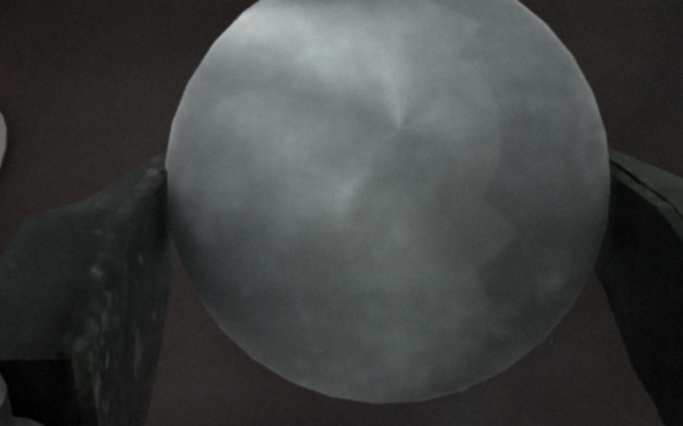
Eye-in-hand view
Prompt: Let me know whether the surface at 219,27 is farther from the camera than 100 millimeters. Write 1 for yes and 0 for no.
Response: 1

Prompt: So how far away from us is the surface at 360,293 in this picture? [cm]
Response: Close to 9.7 centimeters.

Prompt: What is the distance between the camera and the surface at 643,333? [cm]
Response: Looks like 10.4 centimeters.

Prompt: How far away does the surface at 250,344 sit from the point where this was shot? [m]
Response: Roughly 0.110 meters from the viewpoint.

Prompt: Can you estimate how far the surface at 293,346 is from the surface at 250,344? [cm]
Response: approx 0.8 centimeters

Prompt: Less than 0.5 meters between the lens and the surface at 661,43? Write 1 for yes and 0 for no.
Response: 1

